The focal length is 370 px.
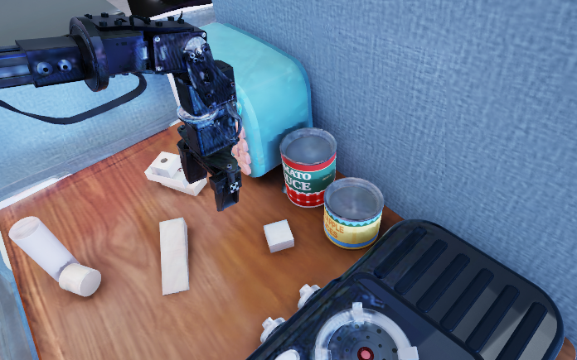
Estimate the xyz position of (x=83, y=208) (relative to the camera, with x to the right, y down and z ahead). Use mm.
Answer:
(-283, 40, 504)

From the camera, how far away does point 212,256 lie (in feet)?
1.435

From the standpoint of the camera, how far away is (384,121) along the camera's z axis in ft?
1.308

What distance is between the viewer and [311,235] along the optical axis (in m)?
0.448

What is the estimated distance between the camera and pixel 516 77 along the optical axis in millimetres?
267

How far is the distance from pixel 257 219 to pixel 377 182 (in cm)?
16.0

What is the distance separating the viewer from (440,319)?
32.6 cm

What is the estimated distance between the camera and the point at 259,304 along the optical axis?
1.285 ft

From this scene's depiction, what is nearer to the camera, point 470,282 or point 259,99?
point 470,282

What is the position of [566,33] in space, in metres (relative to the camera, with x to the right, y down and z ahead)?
(0.173, -0.091, 0.230)

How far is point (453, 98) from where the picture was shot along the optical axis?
1.039 ft

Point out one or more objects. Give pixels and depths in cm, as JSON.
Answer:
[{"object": "long wooden wedge block", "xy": [172, 266], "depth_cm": 42.2}, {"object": "yellow pineapple can", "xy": [353, 213], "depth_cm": 40.6}, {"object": "tall cylinder", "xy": [43, 240], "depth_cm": 37.9}, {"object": "stove knob", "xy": [269, 324], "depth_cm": 34.5}, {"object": "white square block", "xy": [274, 238], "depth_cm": 43.0}]

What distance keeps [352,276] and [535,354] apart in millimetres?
158

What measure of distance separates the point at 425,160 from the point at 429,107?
2.42 inches

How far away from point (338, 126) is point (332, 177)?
0.068 m

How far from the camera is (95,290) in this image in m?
0.416

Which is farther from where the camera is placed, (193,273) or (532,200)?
(193,273)

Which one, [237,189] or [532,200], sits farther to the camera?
[237,189]
